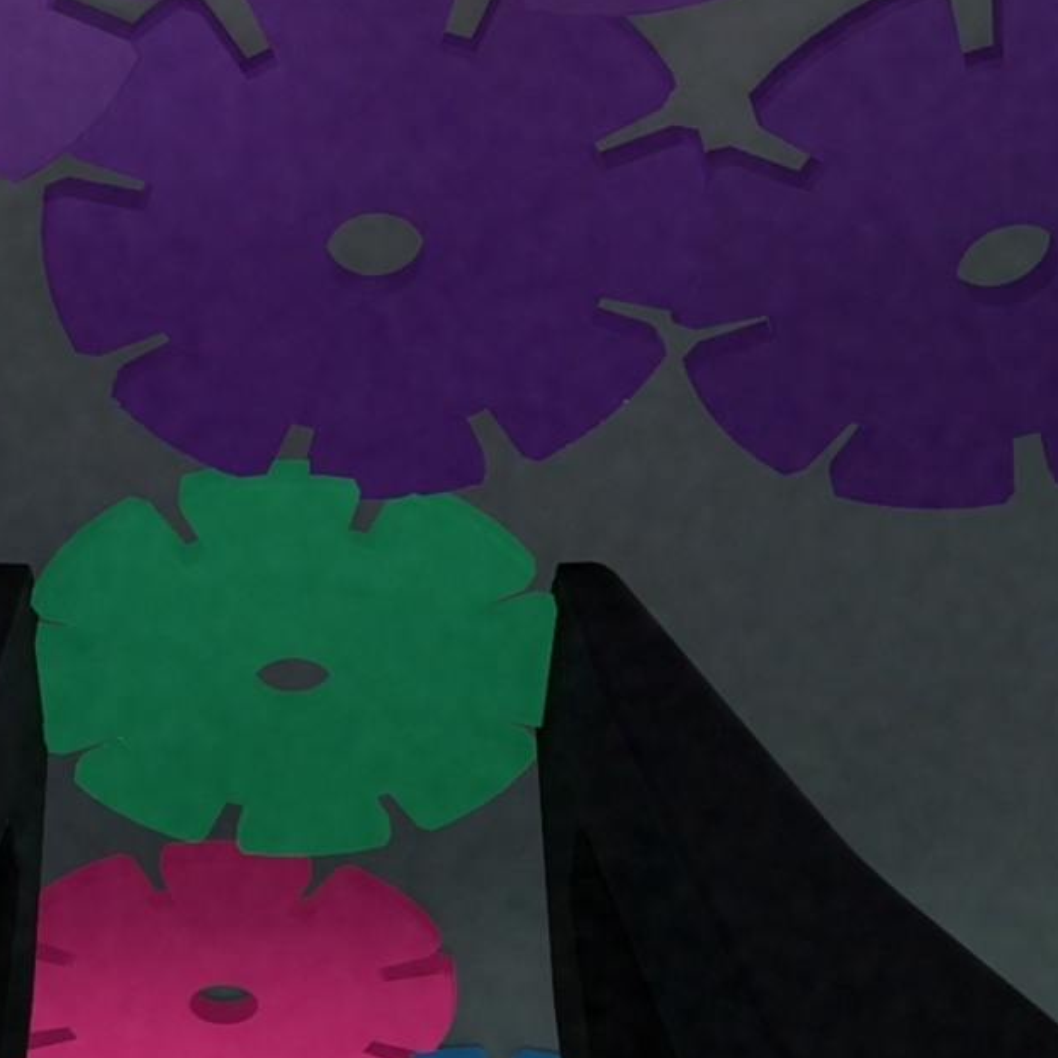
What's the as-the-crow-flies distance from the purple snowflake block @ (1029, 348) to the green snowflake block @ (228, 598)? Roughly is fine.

About 4 cm, straight-line.

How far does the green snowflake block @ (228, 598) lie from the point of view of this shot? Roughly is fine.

Around 11 cm.

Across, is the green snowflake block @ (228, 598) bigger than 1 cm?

Yes.

